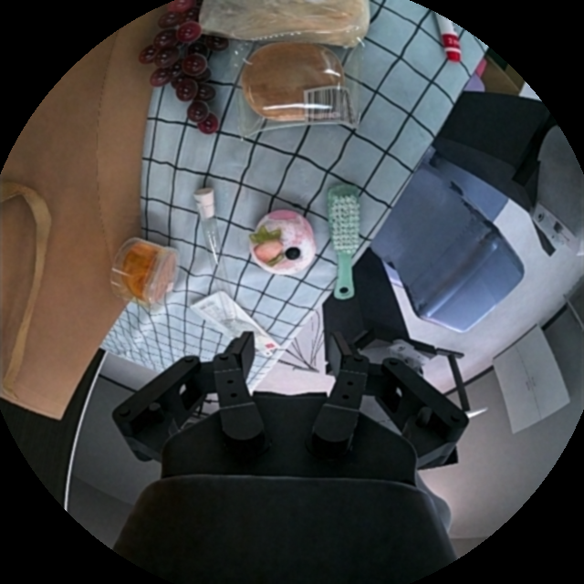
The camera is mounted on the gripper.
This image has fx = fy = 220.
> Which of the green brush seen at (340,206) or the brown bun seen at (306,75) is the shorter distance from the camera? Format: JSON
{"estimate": "brown bun"}
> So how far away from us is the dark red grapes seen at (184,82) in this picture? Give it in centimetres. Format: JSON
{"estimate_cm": 9.9}
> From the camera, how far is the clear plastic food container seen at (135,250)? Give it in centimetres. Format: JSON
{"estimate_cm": 20.3}
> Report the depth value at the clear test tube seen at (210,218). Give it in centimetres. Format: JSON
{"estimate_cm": 20.7}
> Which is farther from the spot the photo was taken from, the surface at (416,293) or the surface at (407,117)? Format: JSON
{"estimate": "surface at (416,293)"}
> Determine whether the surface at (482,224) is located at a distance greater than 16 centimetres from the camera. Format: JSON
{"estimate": true}
